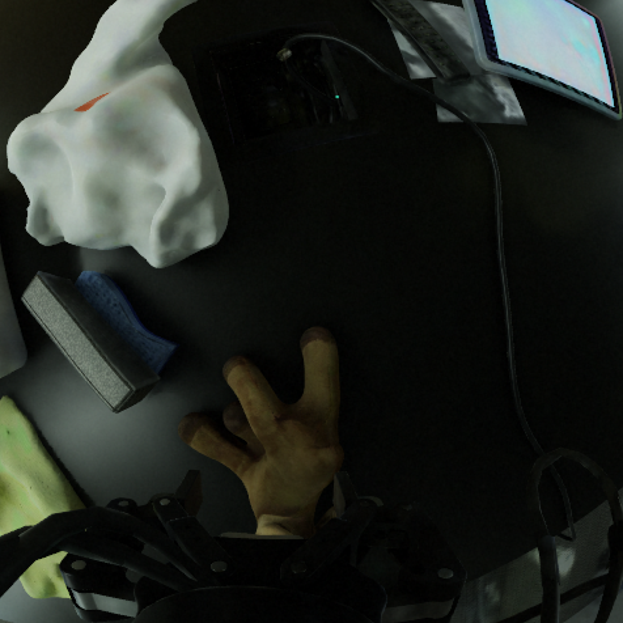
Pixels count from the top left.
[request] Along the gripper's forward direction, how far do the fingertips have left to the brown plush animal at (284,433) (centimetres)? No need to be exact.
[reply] 3 cm
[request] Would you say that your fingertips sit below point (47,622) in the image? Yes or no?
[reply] no
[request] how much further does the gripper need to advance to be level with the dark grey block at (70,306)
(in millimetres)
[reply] 33 mm
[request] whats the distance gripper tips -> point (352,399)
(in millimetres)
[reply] 133 mm
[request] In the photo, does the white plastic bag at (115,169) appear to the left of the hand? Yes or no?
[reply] yes
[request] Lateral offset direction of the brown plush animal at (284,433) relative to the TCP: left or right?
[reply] right
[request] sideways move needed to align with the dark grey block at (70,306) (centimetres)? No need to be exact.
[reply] 15 cm to the left
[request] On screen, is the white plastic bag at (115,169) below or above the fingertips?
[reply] above
